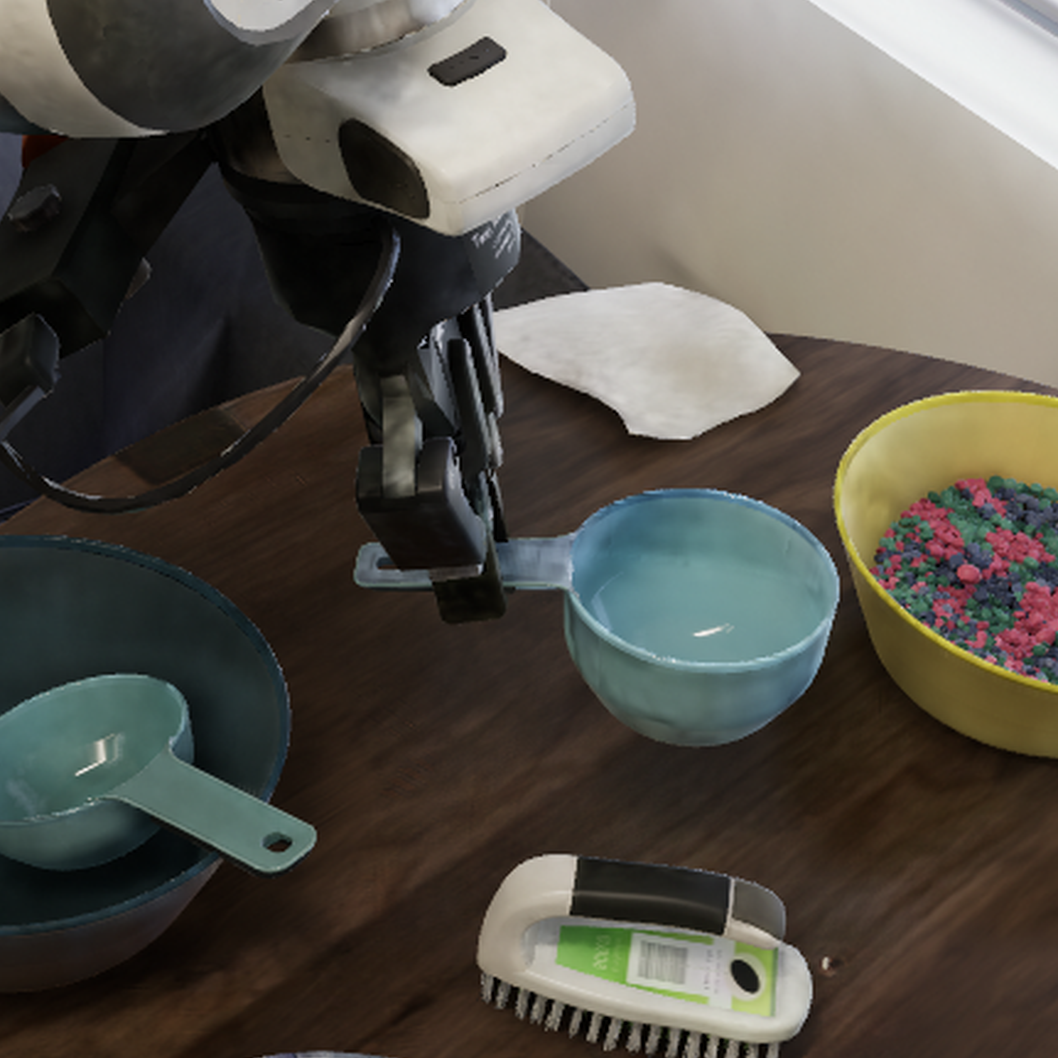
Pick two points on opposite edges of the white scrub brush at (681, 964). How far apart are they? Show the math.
Real size ≈ 10.8 cm
Opposite edges: (481, 927), (812, 989)
Apparent size = √((812 - 481)² + (989 - 927)²) = 337 px
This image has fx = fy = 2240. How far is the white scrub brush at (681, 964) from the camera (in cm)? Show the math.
Distance from the camera = focal length × real size / apparent size = 2240 × 10.8 / 337 = 71.8 cm
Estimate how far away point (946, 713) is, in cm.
83.9
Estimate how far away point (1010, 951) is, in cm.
77.5
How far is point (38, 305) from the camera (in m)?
0.58
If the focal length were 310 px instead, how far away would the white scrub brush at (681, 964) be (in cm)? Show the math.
Distance from the camera = focal length × real size / apparent size = 310 × 10.8 / 337 = 9.9 cm
